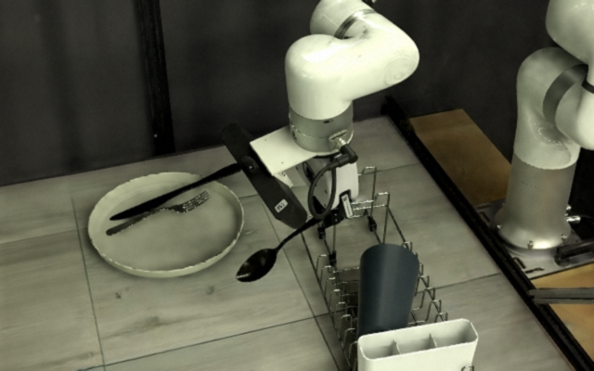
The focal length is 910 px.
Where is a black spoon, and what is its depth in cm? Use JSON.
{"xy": [264, 255], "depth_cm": 128.0}
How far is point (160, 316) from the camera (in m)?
1.34
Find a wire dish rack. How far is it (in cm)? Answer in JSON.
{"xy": [321, 228], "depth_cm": 146.8}
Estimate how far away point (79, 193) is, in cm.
157.0
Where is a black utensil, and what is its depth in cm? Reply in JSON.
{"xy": [230, 171], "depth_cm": 157.0}
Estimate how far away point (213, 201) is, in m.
1.55
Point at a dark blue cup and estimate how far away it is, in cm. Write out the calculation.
Location: (384, 287)
Edges: (358, 291), (414, 293)
Span in pixels = √((414 − 358)² + (293 − 291)²) = 56 px
Physical span ≈ 7.9 cm
Distance from the camera = focal length × physical span / span in pixels = 910 × 7.9 / 56 = 128.4 cm
